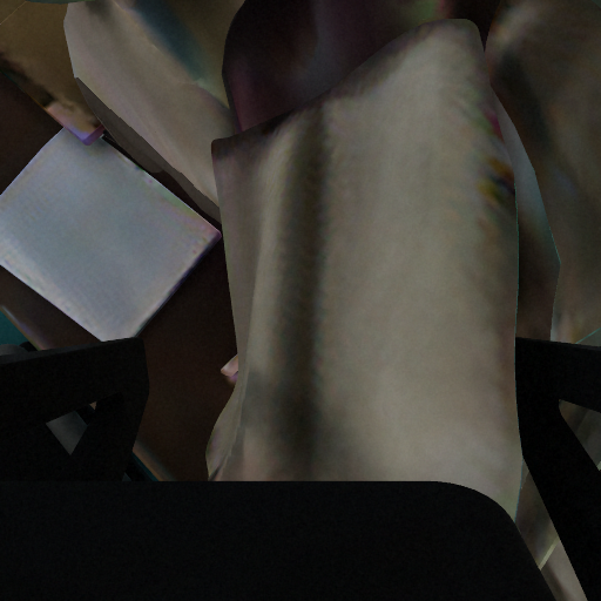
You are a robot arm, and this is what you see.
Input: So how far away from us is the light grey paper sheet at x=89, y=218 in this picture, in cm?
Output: 28.0 cm.
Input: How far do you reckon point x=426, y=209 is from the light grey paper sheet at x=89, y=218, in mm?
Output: 251 mm.
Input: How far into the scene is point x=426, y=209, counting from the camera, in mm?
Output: 84 mm.
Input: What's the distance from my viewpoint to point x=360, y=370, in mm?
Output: 88 mm.
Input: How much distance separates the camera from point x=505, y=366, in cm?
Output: 8.0 cm.
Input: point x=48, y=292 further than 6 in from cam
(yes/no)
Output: Yes.
